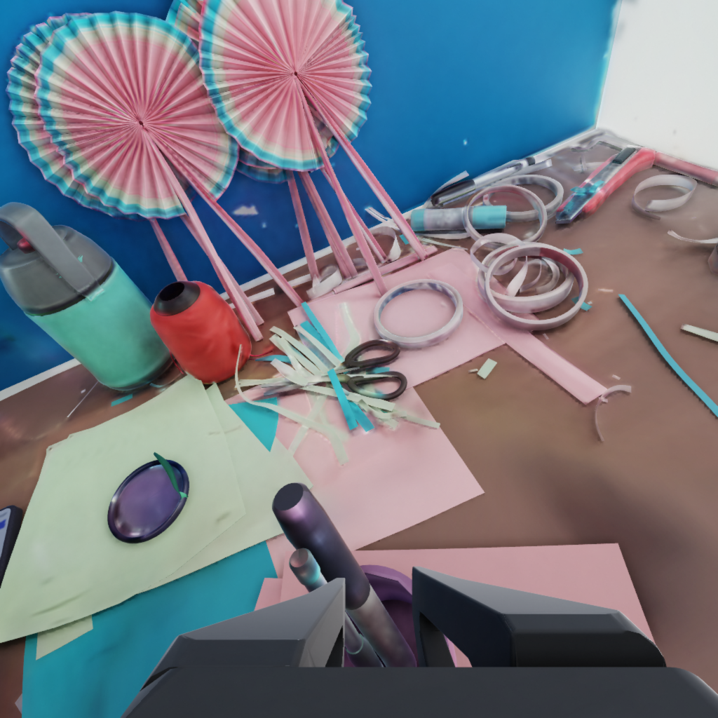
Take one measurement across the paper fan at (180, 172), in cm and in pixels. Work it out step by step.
True size ≈ 13.2 cm
Endpoints: (103, 205), (239, 148)
Apparent size = sqrt((239 - 103)^2 + (205 - 148)^2) = 147 px
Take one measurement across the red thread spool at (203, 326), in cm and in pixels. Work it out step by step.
True size ≈ 7.0 cm
Endpoints: (170, 351), (231, 307)
Apparent size = sqrt((231 - 170)^2 + (351 - 307)^2) = 75 px
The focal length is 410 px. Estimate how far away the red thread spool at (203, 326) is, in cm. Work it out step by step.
Depth = focal length * true size / apparent size = 410 * 7.0 / 75 = 38.3 cm
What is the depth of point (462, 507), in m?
0.285
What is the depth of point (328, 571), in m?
0.160
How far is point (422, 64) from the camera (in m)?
0.425
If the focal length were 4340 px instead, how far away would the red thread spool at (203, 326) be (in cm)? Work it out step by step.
Depth = focal length * true size / apparent size = 4340 * 7.0 / 75 = 405.1 cm
